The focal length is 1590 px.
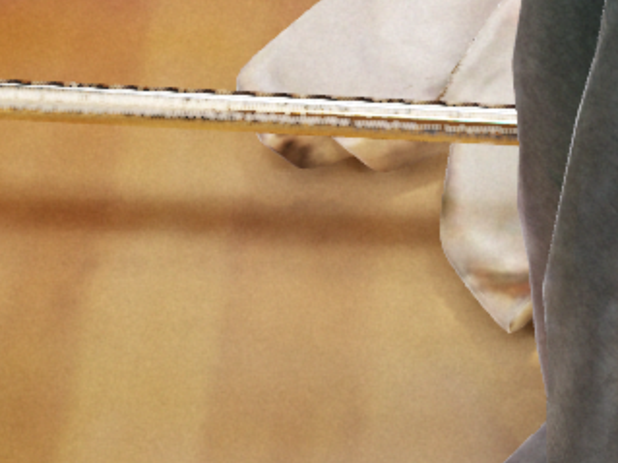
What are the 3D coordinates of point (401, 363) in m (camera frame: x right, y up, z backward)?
(0.033, -0.047, -0.566)

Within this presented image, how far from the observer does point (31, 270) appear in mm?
607

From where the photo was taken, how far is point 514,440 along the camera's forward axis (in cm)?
54.2

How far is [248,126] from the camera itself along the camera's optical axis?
0.50 meters

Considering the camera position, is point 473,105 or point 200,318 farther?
point 200,318

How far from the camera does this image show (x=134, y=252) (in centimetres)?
60.9

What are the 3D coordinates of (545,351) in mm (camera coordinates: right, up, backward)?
(75, -38, -503)

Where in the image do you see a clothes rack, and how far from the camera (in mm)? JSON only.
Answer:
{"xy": [61, 97], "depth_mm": 504}

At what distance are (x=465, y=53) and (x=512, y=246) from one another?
3.33 inches

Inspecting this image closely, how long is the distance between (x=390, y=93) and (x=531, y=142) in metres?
0.17

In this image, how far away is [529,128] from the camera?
1.427 feet

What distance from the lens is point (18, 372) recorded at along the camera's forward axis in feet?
1.89

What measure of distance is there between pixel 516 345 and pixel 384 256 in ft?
0.21

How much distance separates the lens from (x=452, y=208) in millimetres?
578

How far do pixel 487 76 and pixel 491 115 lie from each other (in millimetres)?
118

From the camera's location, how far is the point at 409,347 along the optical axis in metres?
0.57
